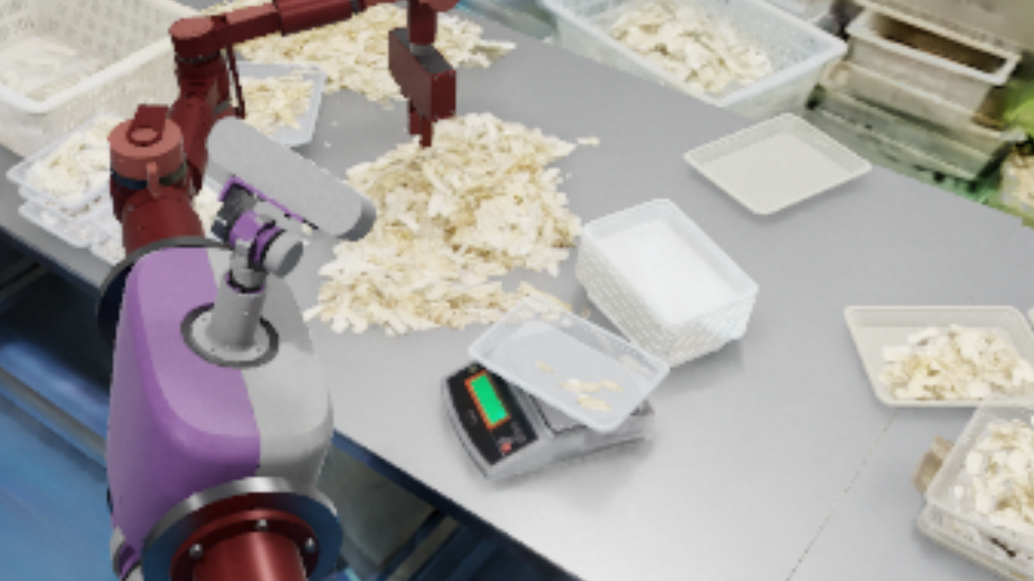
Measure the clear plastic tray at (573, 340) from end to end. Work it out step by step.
Actual size: about 23.7 cm
Endpoints: (495, 322), (642, 402)
Size in the image = sqrt((642 - 495)^2 + (402 - 322)^2) = 167 px
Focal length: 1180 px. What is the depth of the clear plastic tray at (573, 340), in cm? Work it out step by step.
Depth = focal length * actual size / size in the image = 1180 * 23.7 / 167 = 167.5 cm
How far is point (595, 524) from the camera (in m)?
1.55
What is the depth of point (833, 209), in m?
2.04
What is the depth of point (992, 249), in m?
1.96
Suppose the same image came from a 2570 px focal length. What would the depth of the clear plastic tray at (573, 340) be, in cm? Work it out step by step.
Depth = focal length * actual size / size in the image = 2570 * 23.7 / 167 = 364.7 cm
